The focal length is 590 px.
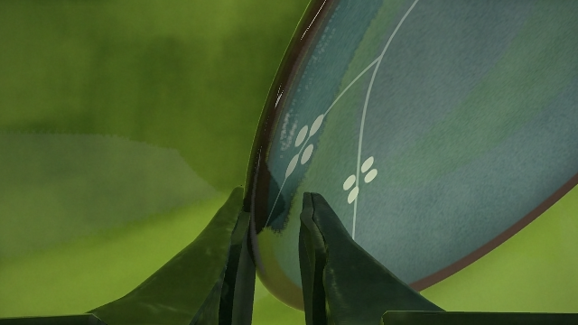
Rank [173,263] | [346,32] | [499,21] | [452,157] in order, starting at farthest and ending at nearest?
1. [452,157]
2. [499,21]
3. [346,32]
4. [173,263]

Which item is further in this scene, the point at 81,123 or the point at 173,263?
the point at 81,123

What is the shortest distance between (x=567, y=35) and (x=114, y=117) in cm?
15.7

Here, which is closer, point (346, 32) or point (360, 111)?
point (346, 32)

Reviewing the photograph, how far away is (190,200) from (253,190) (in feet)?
0.154

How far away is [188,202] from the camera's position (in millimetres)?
166

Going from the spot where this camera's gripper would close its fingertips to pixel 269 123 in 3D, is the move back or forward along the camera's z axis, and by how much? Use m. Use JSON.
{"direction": "back", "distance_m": 0.034}

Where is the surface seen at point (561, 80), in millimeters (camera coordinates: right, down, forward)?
(104, -31, 224)

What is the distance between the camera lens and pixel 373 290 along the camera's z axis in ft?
0.285

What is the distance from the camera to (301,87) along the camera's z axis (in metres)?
0.116

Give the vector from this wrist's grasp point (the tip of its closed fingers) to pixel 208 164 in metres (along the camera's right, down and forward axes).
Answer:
(-0.018, -0.003, 0.014)

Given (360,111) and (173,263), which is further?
(360,111)

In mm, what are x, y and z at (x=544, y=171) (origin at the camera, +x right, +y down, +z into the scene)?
(109, 4, 251)

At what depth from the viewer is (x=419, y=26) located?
152mm

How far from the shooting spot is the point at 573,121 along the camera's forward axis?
242 mm

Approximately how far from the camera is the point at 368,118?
167 millimetres

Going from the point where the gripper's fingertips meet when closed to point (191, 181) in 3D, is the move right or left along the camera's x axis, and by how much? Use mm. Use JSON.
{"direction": "left", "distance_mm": 23}

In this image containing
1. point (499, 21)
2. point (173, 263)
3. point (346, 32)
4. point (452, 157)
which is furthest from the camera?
point (452, 157)

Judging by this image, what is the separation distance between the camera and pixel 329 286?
0.289ft

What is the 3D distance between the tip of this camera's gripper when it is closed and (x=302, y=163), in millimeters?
9

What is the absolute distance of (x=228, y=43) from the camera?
135mm

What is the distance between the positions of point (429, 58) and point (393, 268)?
0.091 m

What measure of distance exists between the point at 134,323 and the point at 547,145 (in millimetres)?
216

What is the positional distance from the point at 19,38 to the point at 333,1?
5.8 centimetres

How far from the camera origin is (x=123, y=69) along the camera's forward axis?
0.409 ft

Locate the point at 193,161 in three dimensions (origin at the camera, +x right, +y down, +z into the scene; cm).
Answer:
(-2.5, 0.0, 15.5)
